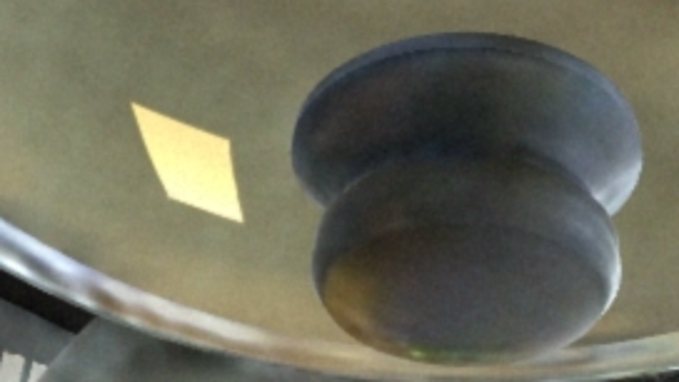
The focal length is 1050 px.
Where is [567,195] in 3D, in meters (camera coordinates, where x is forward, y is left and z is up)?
(0.156, -0.034, -0.001)

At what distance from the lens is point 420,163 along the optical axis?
0.513ft

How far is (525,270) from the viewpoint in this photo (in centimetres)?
15.9

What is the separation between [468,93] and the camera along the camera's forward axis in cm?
16.2

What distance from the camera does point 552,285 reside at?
0.531 feet

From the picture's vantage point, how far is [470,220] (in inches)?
5.97

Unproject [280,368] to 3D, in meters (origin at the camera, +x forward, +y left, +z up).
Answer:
(0.308, 0.016, -0.050)

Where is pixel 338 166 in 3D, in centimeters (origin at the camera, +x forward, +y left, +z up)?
(17.6, 0.0, 0.4)

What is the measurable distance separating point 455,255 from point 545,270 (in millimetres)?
14

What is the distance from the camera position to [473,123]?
0.162 metres

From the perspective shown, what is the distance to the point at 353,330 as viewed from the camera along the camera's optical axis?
17.8 centimetres

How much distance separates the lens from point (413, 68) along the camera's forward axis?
16.3 centimetres

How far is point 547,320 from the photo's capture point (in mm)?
170

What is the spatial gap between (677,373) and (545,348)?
139mm
